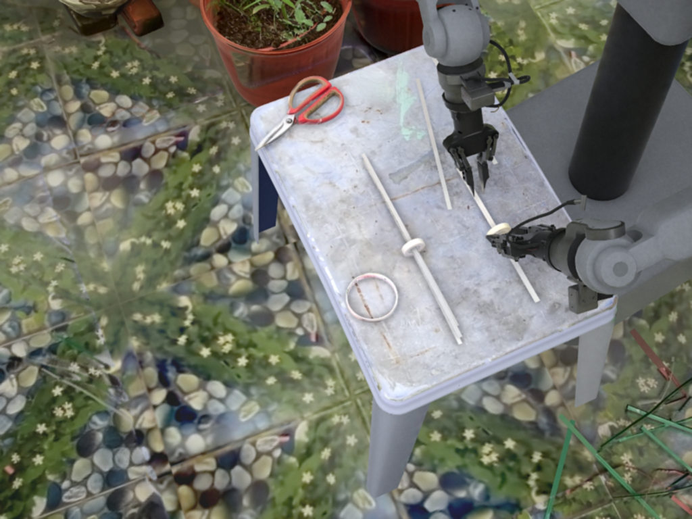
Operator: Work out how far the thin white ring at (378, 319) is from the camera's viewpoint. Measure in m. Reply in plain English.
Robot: The camera sees the thin white ring at (378, 319) at a depth of 1.74 m.
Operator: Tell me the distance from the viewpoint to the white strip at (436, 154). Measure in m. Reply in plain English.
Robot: The range from the camera to the white strip at (436, 154) is 1.90 m.
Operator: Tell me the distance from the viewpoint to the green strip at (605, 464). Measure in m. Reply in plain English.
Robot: The depth of the green strip at (605, 464) is 2.13 m.
